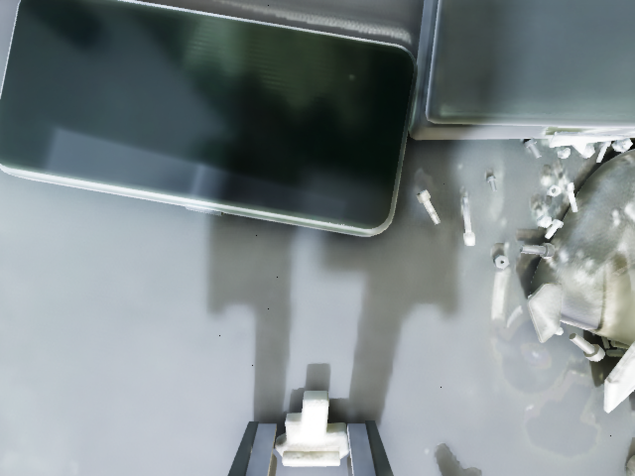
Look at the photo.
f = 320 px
How far must the end effector travel sideways and vertically to aim directly at the long screw at (471, 241) (cm)? No need to be exact.
Answer: 7 centimetres to the right, 9 centimetres up.
What's the left-right, up-down, front-back correction to get the jaws on the black smartphone at (125, 78) (cm)? No need to be exact.
Answer: 7 centimetres to the left, 15 centimetres up, 2 centimetres forward.
Say the move that gets the fingers lined up with pixel (294, 71). I need it in cm. No need to be exact.
Answer: 1 centimetre to the left, 15 centimetres up.
